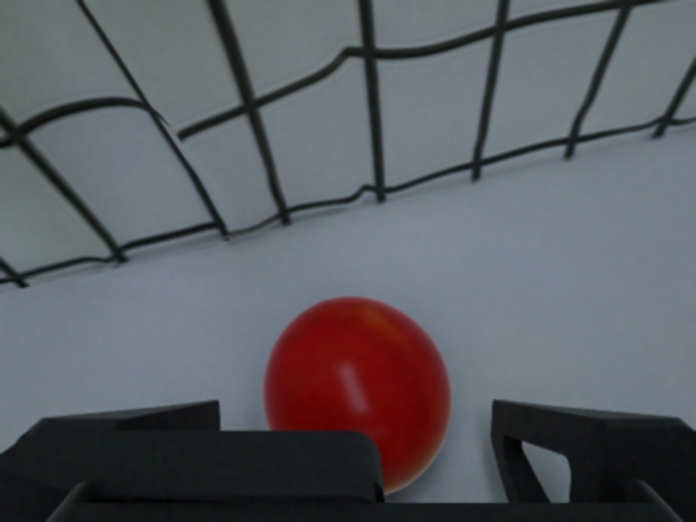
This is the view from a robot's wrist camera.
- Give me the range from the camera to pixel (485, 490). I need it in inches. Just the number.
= 8.9
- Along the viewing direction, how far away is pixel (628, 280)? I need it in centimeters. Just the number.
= 27.0
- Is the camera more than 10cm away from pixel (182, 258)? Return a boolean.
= True
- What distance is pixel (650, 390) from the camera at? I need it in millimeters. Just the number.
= 243
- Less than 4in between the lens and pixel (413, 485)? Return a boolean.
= False
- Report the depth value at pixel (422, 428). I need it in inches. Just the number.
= 7.6
